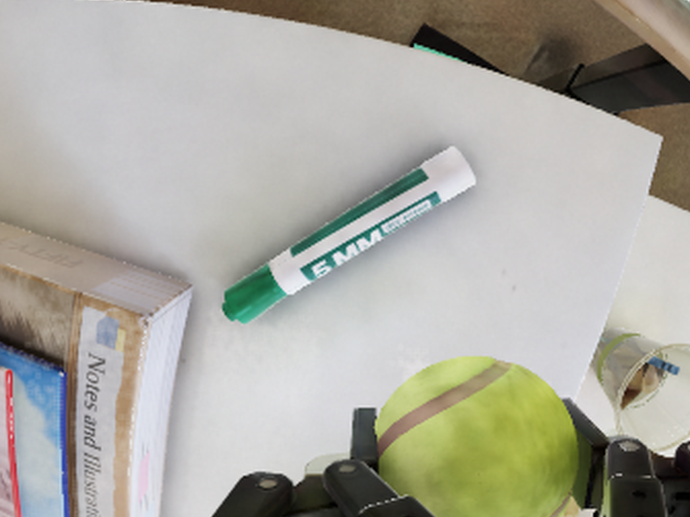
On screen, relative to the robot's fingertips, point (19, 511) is lower.
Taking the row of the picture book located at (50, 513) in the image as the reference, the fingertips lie above it.
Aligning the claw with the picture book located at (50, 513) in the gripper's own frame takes 184 millimeters left and 64 millimeters down.
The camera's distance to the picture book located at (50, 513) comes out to 199 millimeters.
